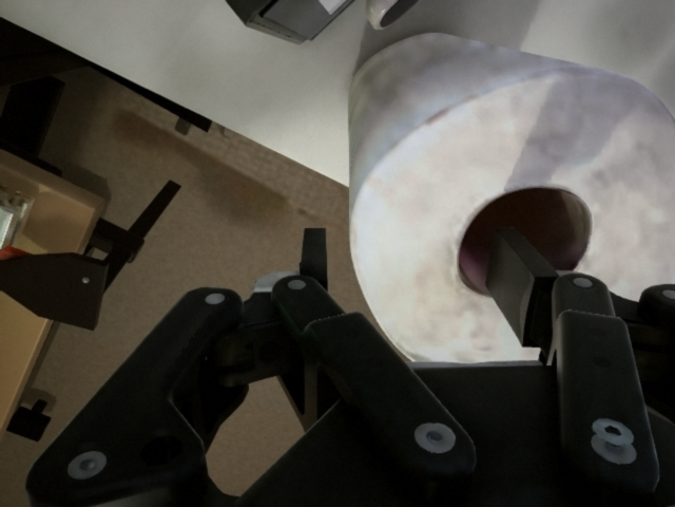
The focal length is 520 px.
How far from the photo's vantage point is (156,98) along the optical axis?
1044 mm

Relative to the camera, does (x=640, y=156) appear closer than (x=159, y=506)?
No

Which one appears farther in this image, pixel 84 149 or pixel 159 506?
pixel 84 149

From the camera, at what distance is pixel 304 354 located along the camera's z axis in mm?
104

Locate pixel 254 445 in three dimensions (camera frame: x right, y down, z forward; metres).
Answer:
(-0.252, 0.584, 1.572)

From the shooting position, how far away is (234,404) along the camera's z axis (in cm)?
11.9

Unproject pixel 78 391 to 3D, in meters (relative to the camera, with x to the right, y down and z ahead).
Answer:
(-0.742, 0.395, 1.478)

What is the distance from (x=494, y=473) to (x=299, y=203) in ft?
3.897

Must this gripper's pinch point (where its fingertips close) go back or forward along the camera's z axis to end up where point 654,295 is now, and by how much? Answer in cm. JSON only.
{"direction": "back", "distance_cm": 5.3}

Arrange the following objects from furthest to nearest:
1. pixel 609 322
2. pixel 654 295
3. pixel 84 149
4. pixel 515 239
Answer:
1. pixel 84 149
2. pixel 515 239
3. pixel 654 295
4. pixel 609 322

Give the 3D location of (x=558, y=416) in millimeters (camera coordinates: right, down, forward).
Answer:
(36, 26, 83)

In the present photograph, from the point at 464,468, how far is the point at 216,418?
62 mm

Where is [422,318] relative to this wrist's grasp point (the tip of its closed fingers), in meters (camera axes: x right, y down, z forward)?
(0.008, 0.024, 0.014)

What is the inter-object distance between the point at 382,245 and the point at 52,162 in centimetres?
124.6

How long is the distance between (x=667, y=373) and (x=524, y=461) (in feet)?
0.213

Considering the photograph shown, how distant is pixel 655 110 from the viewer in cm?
15.5

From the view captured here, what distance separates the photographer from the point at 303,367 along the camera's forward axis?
0.418 ft

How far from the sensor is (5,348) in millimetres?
524

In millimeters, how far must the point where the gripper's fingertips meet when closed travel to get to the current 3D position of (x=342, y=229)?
1107

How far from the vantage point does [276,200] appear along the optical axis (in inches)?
48.91

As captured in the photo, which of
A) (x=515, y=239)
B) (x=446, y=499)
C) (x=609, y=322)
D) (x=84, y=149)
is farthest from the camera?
(x=84, y=149)

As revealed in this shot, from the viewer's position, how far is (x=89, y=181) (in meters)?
1.217

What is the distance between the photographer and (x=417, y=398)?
79 millimetres

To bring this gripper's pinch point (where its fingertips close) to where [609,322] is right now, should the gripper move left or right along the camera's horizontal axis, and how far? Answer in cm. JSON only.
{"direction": "right", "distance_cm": 3.0}

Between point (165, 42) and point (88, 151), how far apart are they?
0.901m

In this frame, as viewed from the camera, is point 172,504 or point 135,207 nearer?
point 172,504

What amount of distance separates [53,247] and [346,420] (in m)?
0.478
